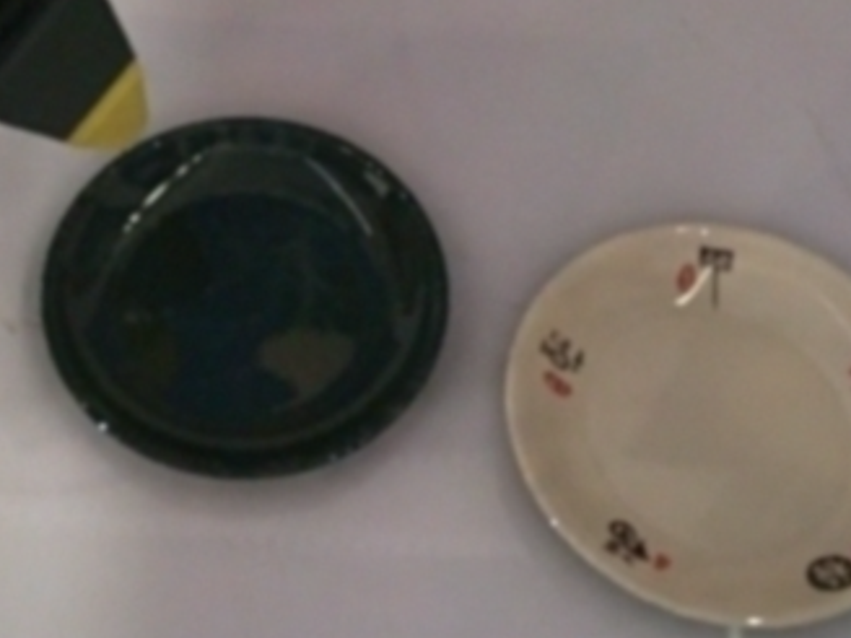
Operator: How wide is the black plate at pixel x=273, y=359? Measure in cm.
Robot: 15.2
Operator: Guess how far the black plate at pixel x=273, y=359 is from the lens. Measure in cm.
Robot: 55.9
